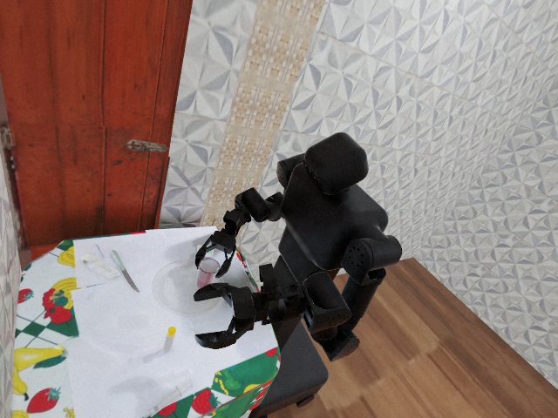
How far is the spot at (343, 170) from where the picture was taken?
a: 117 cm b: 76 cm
b
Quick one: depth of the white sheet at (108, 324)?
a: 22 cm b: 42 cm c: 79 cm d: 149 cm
c
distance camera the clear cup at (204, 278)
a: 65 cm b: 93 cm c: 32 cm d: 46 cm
b
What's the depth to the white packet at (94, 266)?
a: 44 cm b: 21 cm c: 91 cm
c
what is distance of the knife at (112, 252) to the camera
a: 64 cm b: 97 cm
b
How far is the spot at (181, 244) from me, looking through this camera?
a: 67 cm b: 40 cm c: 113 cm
c
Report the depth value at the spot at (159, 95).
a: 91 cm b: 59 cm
a
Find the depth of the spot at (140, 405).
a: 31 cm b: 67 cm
b
